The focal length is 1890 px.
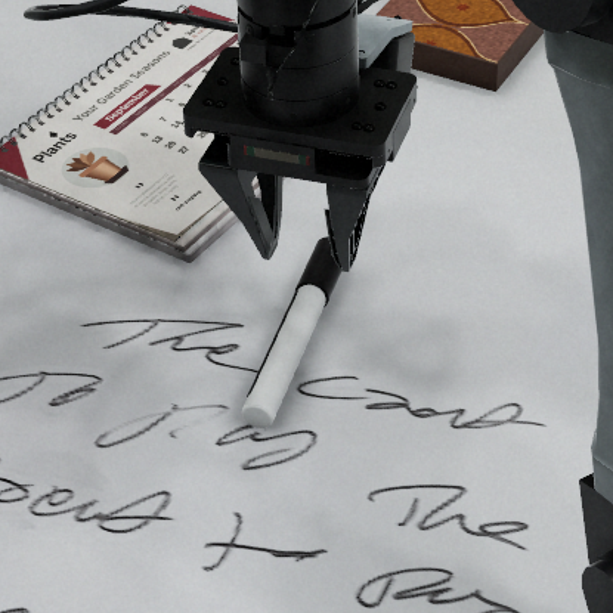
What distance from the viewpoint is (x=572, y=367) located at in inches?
39.62

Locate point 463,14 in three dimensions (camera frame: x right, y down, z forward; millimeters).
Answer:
(103, -192, 1235)

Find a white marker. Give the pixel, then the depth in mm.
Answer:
[299, 316], 1016 mm

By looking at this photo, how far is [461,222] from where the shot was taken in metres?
1.104

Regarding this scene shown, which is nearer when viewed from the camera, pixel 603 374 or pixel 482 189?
pixel 603 374

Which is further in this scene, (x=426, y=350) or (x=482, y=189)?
(x=482, y=189)

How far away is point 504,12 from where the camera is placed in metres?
1.236

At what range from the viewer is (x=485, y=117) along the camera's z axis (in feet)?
3.884

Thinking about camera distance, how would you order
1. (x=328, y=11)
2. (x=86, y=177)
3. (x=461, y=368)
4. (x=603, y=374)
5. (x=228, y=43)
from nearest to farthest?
(x=603, y=374)
(x=328, y=11)
(x=461, y=368)
(x=86, y=177)
(x=228, y=43)

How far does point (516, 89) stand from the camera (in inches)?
47.50

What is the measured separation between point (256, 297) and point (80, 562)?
208mm

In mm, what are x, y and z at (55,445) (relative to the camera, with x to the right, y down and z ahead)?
(-128, 71, 974)

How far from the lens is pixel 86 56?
4.093 feet

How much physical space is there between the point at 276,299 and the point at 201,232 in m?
0.066

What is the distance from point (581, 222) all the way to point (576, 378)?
0.135m

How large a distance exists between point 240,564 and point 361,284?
215mm

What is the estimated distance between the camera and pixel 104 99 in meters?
1.188

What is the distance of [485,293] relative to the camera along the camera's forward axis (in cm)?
105.5
